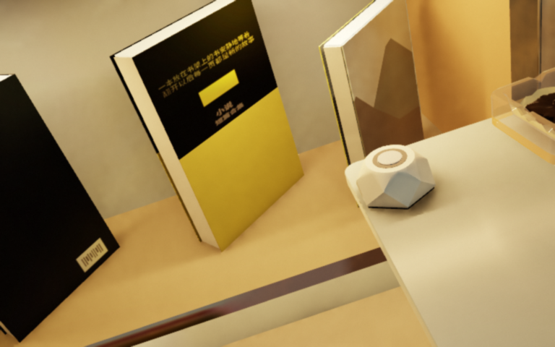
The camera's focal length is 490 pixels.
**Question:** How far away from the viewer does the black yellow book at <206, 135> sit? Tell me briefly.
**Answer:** About 552mm.

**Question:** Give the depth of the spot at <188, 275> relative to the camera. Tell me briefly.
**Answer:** It's roughly 587mm from the lens.

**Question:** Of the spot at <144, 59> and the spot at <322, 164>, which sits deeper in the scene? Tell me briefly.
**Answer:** My answer is the spot at <322, 164>.

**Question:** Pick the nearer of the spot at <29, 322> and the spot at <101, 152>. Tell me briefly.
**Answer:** Should be the spot at <29, 322>.

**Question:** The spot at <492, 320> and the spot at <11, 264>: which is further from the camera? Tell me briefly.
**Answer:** Looks like the spot at <11, 264>.

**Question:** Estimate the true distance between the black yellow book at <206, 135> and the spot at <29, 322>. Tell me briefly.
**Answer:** It comes to 307mm.

